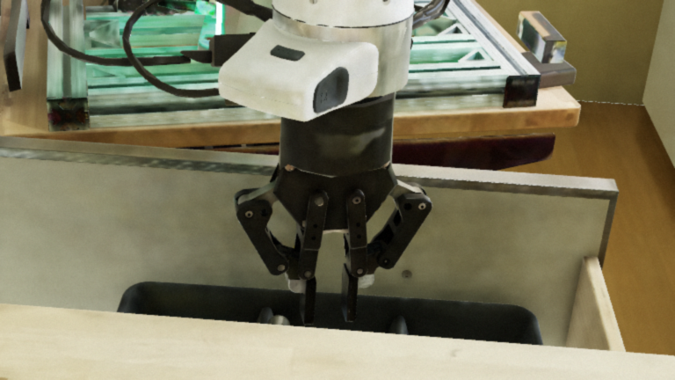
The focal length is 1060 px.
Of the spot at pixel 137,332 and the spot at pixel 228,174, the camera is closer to the spot at pixel 137,332.
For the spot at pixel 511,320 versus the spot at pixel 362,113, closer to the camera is the spot at pixel 362,113.
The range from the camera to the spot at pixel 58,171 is 0.84 meters.
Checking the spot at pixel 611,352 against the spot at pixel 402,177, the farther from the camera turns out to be the spot at pixel 402,177.
